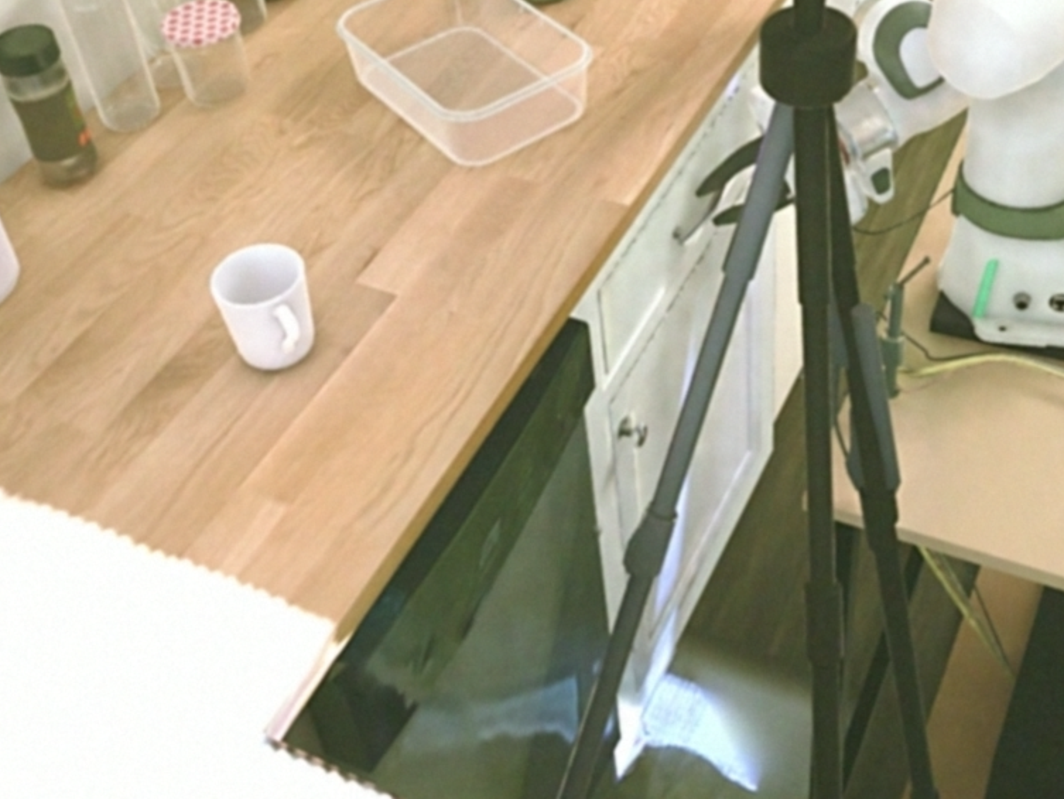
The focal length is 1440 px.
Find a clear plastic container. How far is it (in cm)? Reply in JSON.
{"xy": [488, 71], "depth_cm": 162.7}
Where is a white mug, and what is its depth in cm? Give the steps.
Pixel: (242, 294)
Edge pixels: (243, 249), (296, 361)
Apparent size = sqrt((296 - 243)^2 + (361 - 249)^2) = 124 px
Real size: about 11.1 cm
Distance from the camera = focal length * real size / apparent size = 1440 * 11.1 / 124 = 128.9 cm
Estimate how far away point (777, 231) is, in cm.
202.9
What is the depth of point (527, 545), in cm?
141.2
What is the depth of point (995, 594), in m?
1.958
